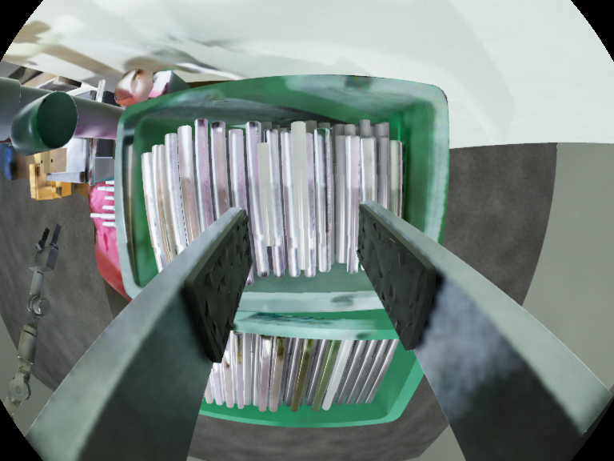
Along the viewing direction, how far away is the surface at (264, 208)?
7.4 inches.

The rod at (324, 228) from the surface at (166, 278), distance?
6.9 inches.

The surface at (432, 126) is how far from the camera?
6.7 inches.

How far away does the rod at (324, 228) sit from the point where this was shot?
8.2 inches.

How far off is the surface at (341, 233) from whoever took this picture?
8.9 inches.

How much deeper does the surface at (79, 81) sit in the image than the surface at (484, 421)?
6.6 inches.

